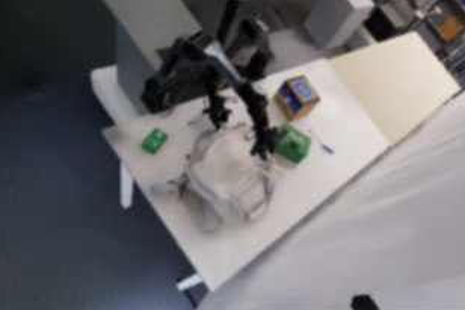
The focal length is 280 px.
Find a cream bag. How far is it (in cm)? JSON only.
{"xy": [221, 191], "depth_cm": 101.5}
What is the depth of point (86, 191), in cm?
163.4
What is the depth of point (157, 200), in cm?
104.3
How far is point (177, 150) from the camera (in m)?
1.154
